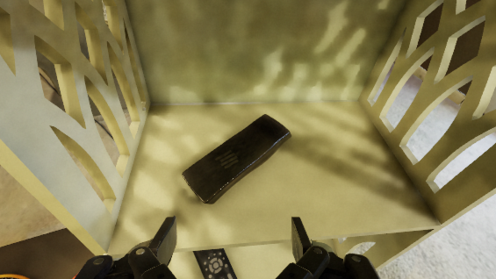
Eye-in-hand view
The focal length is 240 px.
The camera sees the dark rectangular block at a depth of 11.7 in.
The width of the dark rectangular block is 2.1 in.
